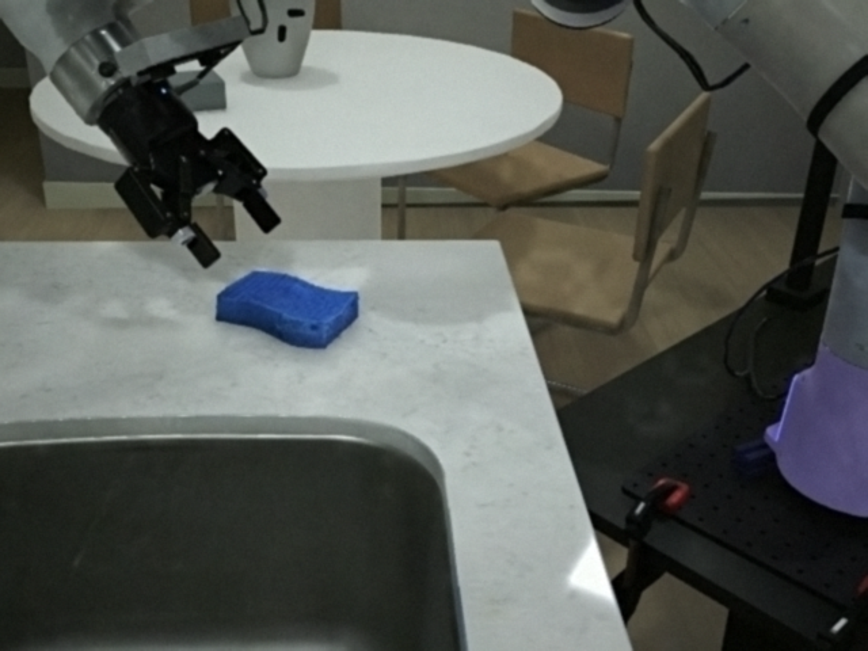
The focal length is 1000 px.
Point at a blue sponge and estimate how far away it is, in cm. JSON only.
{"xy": [267, 309], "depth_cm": 87.7}
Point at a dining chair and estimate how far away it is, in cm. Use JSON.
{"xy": [604, 297], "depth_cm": 205.7}
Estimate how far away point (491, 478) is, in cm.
71.1
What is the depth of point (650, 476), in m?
1.01
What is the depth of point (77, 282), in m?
0.97
